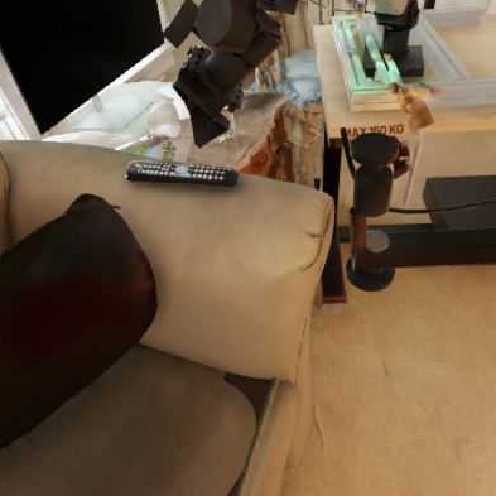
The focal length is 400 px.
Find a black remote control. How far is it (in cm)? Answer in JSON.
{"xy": [144, 172], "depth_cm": 72.4}
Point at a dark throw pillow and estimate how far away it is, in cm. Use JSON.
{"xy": [30, 324], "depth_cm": 54.1}
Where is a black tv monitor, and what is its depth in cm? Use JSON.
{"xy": [73, 8], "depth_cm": 98.6}
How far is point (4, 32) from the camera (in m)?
0.836
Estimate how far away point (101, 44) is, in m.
1.104
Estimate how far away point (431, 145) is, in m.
1.951
